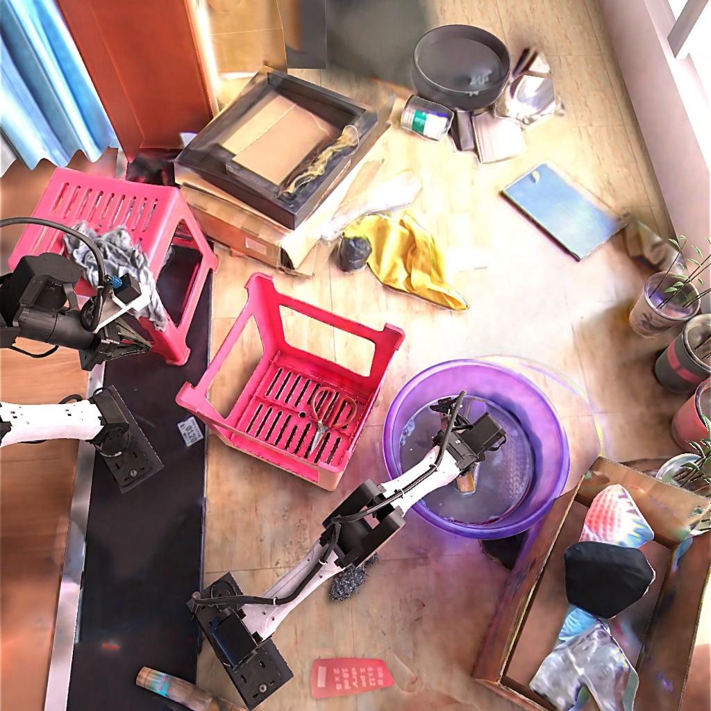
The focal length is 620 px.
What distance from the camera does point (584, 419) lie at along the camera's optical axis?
145.0 centimetres

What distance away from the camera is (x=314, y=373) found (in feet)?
4.81

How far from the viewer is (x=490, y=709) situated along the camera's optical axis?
1.19m

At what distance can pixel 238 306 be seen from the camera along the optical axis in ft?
5.09

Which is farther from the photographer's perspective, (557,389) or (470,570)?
(557,389)

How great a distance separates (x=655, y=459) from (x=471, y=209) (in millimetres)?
792

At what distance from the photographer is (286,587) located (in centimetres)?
100.9

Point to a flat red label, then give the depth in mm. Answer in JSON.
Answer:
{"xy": [352, 675], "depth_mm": 1210}

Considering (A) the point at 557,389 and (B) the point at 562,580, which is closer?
(B) the point at 562,580

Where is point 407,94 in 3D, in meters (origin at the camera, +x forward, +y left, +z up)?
(1.873, -0.159, 0.792)

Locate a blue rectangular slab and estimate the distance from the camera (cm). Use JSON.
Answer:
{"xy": [573, 217], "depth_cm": 167.9}

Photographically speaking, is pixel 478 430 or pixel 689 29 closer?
pixel 478 430

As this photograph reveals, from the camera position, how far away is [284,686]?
3.941ft

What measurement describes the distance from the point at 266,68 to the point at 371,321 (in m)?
0.76

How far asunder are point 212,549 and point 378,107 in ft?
4.36

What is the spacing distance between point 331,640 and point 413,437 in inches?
17.86

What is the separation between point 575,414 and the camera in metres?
1.46

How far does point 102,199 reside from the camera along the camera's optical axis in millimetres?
1305

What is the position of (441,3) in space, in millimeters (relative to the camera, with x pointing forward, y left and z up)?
(2051, -285, 1170)

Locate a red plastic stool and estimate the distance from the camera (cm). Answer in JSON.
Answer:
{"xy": [269, 304], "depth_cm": 131.8}

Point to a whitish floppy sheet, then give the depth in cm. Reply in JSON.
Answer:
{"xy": [401, 189], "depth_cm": 165.7}
